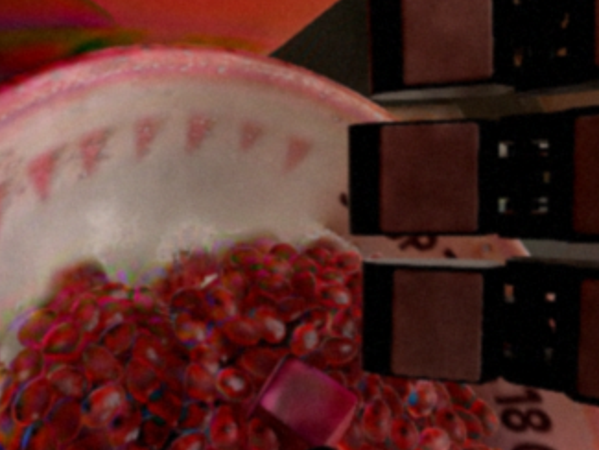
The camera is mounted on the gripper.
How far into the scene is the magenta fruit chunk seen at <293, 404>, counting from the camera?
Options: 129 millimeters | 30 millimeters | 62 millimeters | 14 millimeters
129 millimeters
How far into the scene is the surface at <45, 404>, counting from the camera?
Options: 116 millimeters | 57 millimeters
116 millimeters
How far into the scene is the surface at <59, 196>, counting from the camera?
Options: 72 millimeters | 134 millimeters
134 millimeters
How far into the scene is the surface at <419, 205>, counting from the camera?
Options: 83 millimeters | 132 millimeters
132 millimeters
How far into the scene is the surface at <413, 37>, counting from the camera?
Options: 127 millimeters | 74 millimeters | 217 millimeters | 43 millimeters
127 millimeters
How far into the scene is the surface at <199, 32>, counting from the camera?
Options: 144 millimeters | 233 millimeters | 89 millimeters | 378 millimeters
144 millimeters
